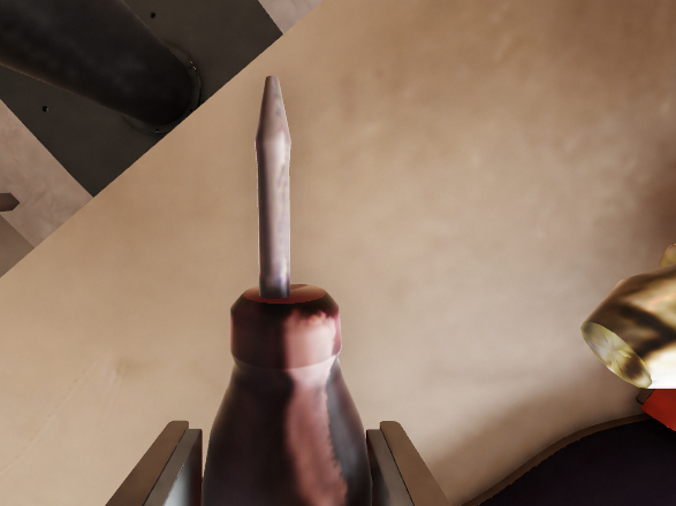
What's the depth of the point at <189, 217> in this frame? 0.087 m.
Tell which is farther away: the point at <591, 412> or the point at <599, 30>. The point at <591, 412>.
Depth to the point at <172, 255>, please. 0.089 m.
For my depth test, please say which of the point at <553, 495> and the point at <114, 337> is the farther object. The point at <553, 495>.
